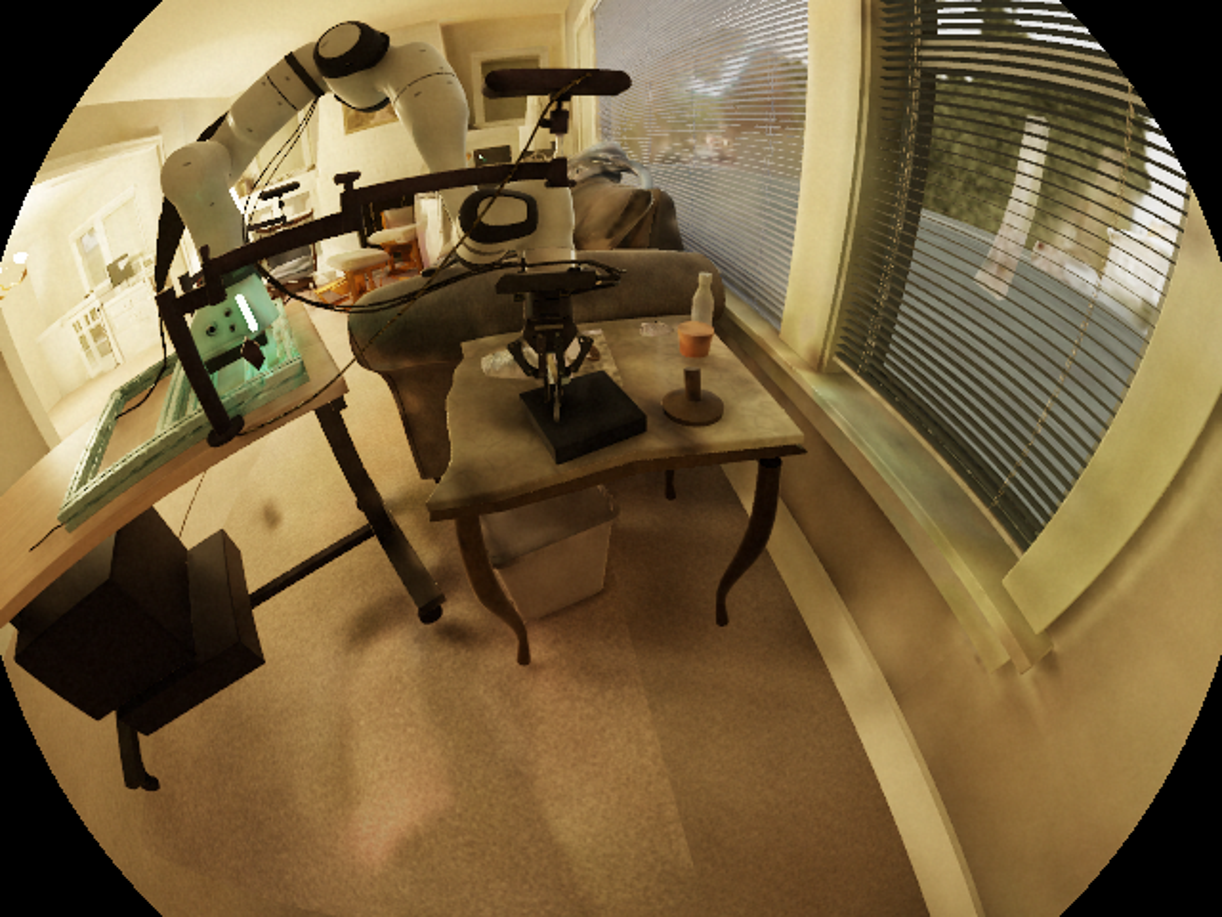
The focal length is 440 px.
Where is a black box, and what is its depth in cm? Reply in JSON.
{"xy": [602, 405], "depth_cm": 66.2}
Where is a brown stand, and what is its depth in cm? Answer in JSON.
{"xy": [684, 407], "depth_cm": 67.4}
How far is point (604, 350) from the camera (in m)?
0.845
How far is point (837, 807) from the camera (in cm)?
64.5
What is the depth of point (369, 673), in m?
0.912
